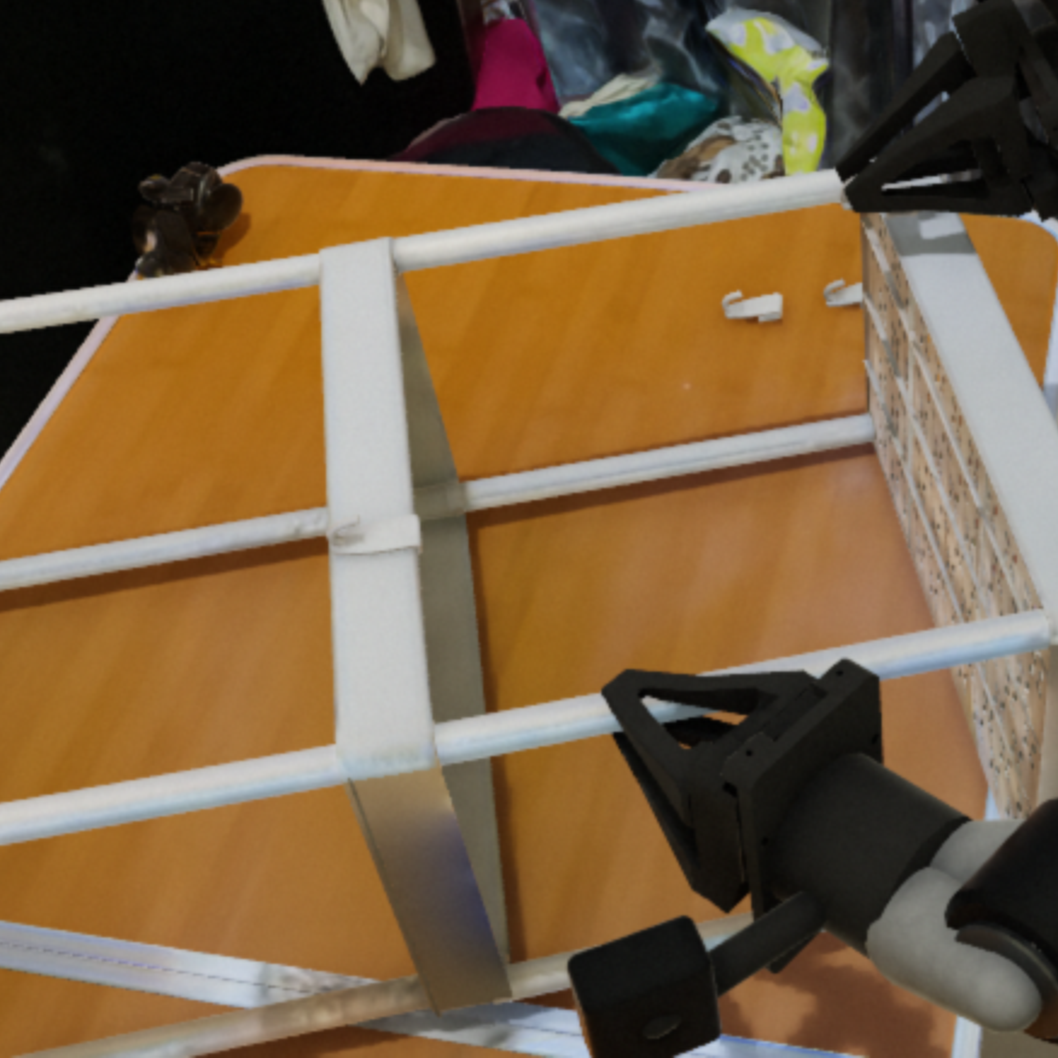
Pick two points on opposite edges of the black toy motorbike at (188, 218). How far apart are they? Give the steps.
True size ≈ 6.9 cm
Opposite edges: (130, 224), (238, 214)
Size in pixels = √((238 - 130)² + (224 - 214)²) = 108 px
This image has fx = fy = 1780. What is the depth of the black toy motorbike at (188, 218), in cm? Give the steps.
Depth = focal length × true size / size in pixels = 1780 × 6.9 / 108 = 113.7 cm
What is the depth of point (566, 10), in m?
2.268
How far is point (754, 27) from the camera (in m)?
2.101
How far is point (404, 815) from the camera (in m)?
0.656
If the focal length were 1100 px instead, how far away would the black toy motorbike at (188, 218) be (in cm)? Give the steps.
Depth = focal length × true size / size in pixels = 1100 × 6.9 / 108 = 70.3 cm
